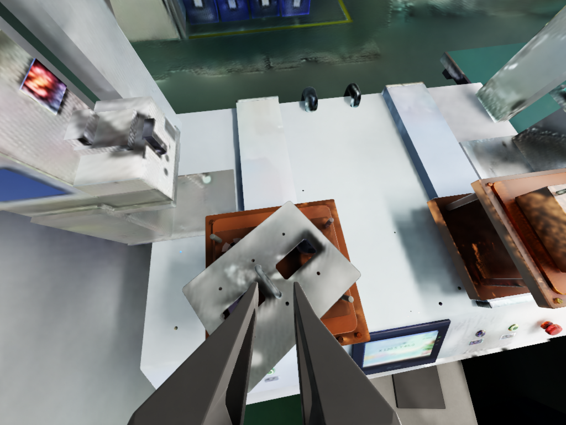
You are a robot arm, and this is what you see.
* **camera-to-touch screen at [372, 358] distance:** 39 cm
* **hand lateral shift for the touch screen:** 20 cm right
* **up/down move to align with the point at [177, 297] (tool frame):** 23 cm down
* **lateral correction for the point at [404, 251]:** right
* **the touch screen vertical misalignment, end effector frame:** 35 cm down
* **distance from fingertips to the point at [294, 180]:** 37 cm
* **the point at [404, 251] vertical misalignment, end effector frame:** 16 cm down
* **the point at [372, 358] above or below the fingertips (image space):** below
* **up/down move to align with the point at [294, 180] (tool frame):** 4 cm down
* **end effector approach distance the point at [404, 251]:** 24 cm
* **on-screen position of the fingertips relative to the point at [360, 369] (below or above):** above
